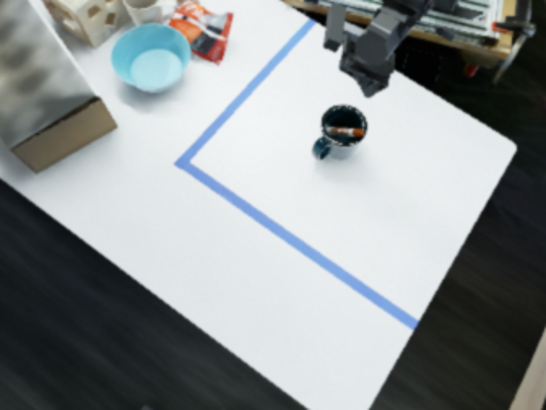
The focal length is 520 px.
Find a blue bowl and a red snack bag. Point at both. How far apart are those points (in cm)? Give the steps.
Blue bowl: pixel (163, 67), depth ~ 126.1 cm
Red snack bag: pixel (200, 26), depth ~ 123.7 cm
Offset in the image plane ~ 13.4 cm
Depth offset = 126.1 - 123.7 = 2.4 cm
Total distance = sqrt(offset in the image plane**2 + depth offset**2) = sqrt(13.4**2 + 2.4**2) = 13.6 cm
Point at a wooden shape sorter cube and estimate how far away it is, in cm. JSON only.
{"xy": [95, 10], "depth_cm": 130.6}
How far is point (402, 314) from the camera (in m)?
1.076
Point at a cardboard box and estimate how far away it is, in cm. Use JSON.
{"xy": [43, 83], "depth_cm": 105.9}
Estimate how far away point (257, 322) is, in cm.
104.1
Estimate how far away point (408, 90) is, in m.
1.308
